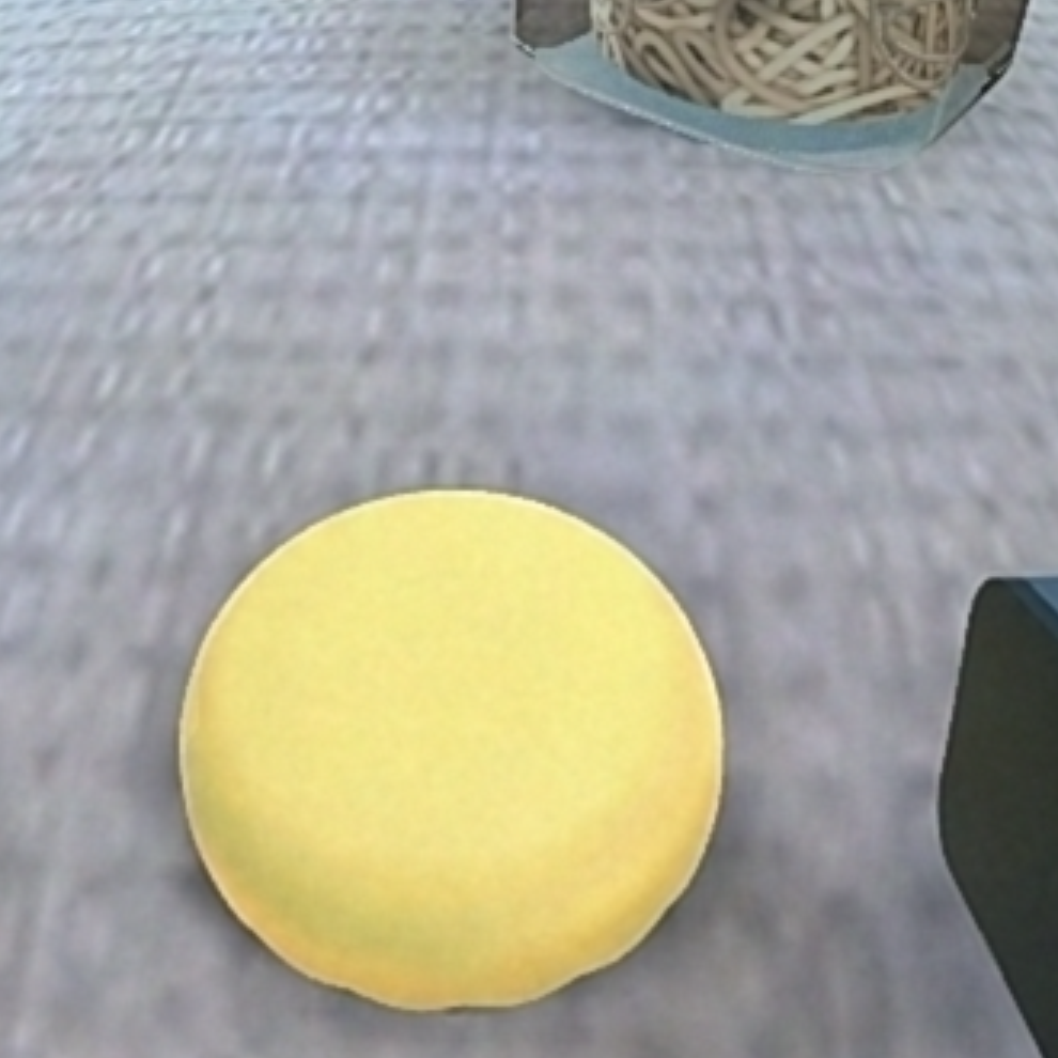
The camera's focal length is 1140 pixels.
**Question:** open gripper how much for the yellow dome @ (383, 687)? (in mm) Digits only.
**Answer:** 43

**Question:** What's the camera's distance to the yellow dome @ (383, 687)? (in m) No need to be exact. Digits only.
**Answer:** 0.08

